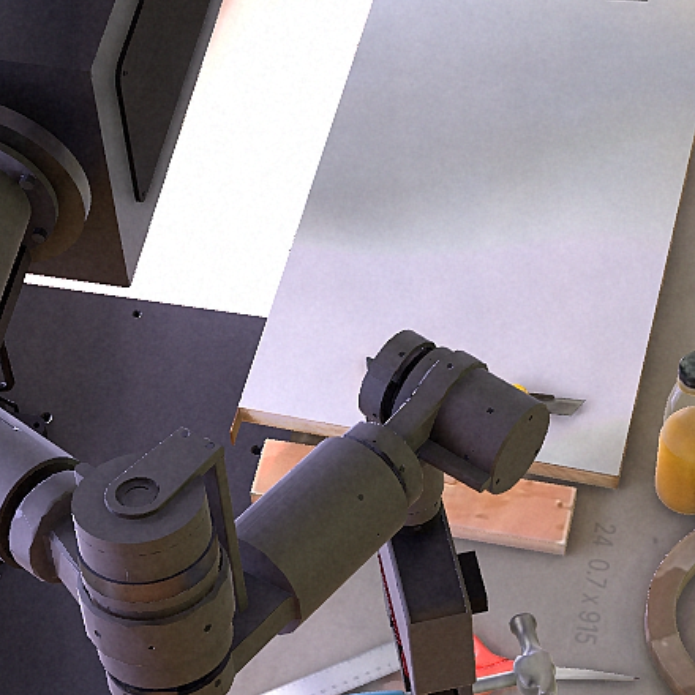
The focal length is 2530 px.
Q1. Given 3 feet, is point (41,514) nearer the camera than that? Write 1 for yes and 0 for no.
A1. 0

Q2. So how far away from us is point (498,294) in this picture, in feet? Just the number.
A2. 7.6

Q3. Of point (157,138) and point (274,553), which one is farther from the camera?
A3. point (157,138)

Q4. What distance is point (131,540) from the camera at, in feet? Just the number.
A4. 4.4

